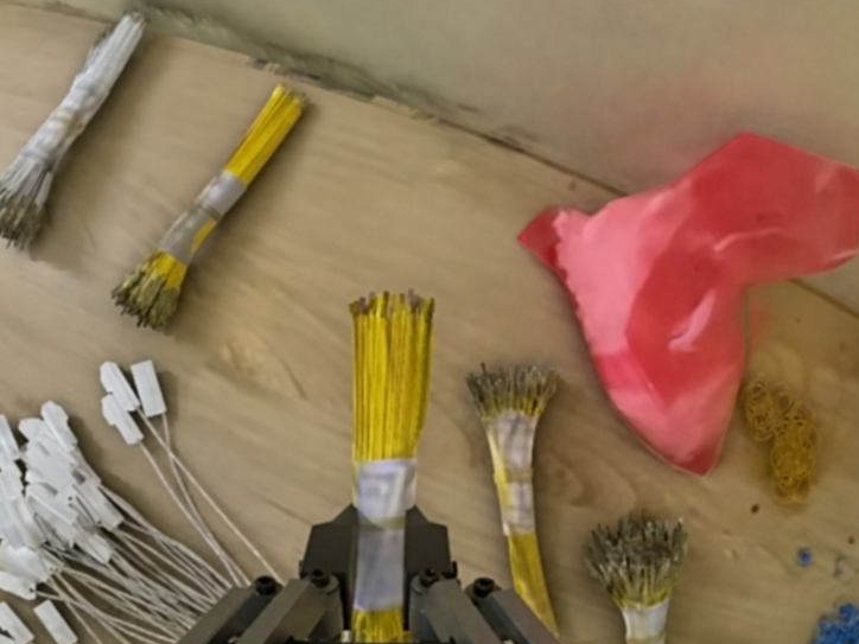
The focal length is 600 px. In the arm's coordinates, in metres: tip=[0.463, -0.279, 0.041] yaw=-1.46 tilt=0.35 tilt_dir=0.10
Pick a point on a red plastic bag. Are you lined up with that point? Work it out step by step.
Red plastic bag: pixel (649, 329)
Spot straight below the gripper: (385, 484)
Offset right in the picture ≈ 0.105 m
Offset up in the picture ≈ 0.062 m
Picture right, in the arm's axes = (cos(yaw), sin(yaw)) = (cos(-1.46), sin(-1.46)) = (0.111, -0.994)
Picture up, in the arm's axes = (-sin(yaw), cos(yaw)) = (0.994, 0.111)
Move = offset right × picture right + offset up × picture up = 0.105 × (0.111, -0.994) + 0.062 × (0.994, 0.111) = (0.073, -0.097) m
Target = tip + move = (0.463, -0.279) + (0.073, -0.097) = (0.536, -0.376) m
Distance to move = √(0.073² + (-0.097)²) = 0.121 m
Lined up (within 0.02 m)? 0.121 ≥ 0.02, so no
